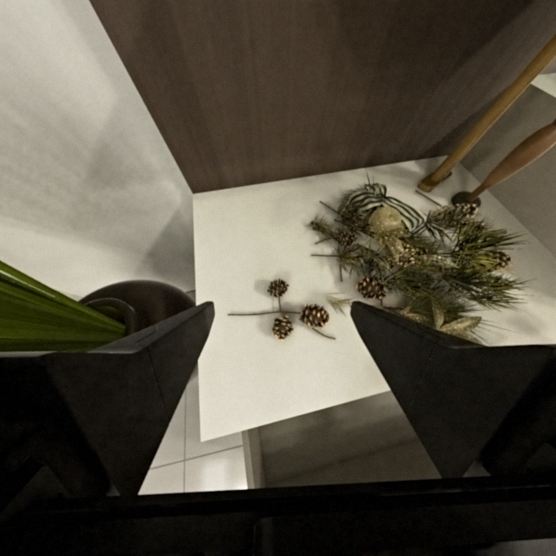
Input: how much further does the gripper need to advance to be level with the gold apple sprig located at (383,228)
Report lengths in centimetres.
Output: 26.8 centimetres
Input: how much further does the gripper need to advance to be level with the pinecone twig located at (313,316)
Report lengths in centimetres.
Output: 16.6 centimetres
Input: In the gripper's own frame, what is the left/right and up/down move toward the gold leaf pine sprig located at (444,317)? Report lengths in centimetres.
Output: 29.3 centimetres to the right, then 11.2 centimetres down
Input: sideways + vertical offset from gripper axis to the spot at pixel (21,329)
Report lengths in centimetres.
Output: 33.2 centimetres to the left, then 8.3 centimetres down
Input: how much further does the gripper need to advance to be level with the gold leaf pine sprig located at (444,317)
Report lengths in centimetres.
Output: 14.7 centimetres
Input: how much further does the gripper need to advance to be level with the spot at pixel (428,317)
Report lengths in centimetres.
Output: 16.2 centimetres
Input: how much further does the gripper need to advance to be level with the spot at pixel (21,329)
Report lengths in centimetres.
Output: 10.4 centimetres
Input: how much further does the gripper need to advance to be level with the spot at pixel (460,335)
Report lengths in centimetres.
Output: 12.4 centimetres
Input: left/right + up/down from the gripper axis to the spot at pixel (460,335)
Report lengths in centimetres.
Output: 30.4 centimetres to the right, then 13.2 centimetres down
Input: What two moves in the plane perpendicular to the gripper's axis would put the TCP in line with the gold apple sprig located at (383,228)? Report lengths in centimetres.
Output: 22.9 centimetres to the right, then 3.0 centimetres up
